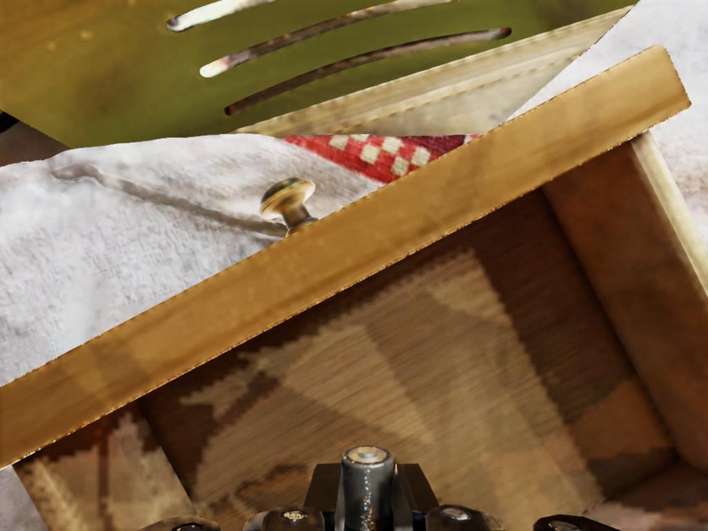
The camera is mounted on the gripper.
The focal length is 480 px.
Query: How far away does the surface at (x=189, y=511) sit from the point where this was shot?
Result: Approximately 18.1 cm.
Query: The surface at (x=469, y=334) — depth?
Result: Close to 18.6 cm.
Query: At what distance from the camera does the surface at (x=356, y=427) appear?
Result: Its depth is about 18.6 cm.
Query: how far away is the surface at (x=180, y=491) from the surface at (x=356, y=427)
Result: Estimated: 7.0 cm.
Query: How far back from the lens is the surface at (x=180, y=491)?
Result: That's 18.1 cm.
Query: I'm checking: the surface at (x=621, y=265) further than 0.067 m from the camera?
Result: Yes.
